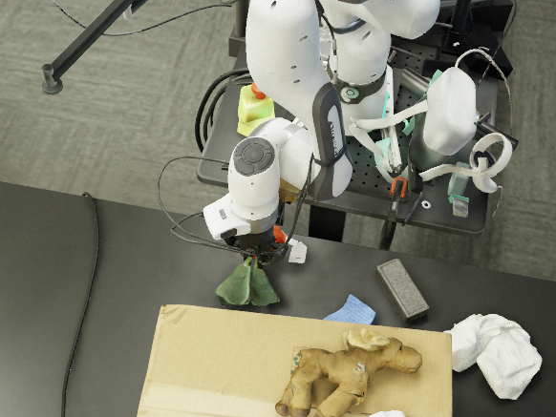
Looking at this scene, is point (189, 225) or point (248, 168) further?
point (189, 225)

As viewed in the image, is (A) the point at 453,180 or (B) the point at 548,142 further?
(B) the point at 548,142

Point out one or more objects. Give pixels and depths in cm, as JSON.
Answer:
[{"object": "white vr controller", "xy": [505, 156], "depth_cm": 155.7}, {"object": "dark grey duster", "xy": [390, 281], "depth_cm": 162.5}, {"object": "white towel", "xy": [488, 346], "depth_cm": 153.4}, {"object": "brown moose plushie", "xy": [372, 354], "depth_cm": 124.2}]

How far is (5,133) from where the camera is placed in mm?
2793

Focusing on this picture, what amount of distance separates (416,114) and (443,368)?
0.531 meters

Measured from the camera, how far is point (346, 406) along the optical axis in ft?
3.954

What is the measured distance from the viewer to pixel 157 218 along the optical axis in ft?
5.694

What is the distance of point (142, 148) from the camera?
276.0 centimetres

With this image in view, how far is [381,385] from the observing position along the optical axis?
4.139 ft

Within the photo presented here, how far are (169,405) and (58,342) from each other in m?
0.431

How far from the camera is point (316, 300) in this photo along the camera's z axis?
5.364 feet

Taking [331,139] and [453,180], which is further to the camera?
[453,180]

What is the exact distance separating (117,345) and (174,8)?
1.861 meters

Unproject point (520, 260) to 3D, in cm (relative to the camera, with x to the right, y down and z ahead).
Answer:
(73.7, 16.0, 252.8)

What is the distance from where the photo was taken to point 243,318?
1.322 metres

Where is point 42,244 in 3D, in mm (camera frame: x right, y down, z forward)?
(-483, 74, 1699)

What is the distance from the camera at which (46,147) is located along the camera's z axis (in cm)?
276.1

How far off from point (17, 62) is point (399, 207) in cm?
182.3
